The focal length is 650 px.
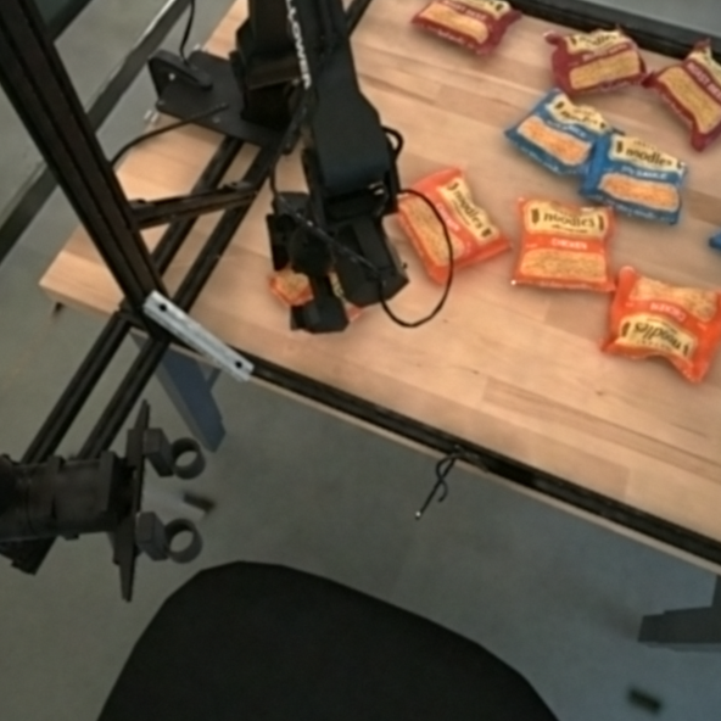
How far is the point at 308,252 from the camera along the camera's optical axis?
0.67 meters

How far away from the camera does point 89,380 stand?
72.6 centimetres

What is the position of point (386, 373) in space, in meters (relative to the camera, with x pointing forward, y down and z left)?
(0.769, 0.015, -0.031)

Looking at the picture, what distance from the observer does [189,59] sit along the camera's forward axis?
0.92m

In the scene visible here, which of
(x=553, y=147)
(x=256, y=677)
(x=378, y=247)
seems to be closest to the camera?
(x=378, y=247)

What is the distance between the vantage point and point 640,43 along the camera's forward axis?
1.01 meters

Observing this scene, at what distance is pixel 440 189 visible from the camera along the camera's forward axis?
2.755 feet

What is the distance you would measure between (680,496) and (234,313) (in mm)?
552

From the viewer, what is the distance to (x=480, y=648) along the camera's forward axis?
2.862 ft

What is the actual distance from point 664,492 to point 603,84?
59.0 cm

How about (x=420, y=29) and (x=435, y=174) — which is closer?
(x=435, y=174)

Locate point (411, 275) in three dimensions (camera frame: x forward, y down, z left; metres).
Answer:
(0.825, -0.108, -0.064)

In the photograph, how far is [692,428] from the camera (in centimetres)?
76.3

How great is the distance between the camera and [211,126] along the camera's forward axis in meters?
0.88

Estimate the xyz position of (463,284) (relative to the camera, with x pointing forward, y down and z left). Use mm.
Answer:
(824, -97, -130)

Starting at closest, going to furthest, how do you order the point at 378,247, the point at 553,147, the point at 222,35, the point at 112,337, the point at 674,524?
the point at 378,247 → the point at 674,524 → the point at 112,337 → the point at 553,147 → the point at 222,35

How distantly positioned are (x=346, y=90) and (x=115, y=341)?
405 mm

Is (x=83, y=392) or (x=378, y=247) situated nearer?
(x=378, y=247)

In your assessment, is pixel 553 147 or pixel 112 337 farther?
pixel 553 147

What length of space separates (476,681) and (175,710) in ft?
1.23

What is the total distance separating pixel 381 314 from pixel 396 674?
45.2 centimetres

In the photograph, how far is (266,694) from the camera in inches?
31.24

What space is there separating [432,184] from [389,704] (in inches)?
25.84
